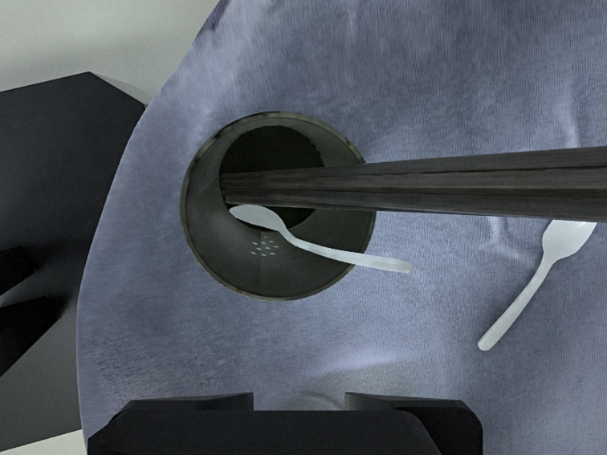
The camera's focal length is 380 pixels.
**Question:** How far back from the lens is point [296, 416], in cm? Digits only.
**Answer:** 8.2

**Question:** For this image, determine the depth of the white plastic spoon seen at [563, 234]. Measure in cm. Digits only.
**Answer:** 30.4

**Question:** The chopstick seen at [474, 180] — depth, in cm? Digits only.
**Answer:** 12.3

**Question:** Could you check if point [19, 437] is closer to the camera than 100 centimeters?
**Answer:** yes

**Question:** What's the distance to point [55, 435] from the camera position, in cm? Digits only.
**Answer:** 72.1

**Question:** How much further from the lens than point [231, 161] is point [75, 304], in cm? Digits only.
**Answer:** 39.9

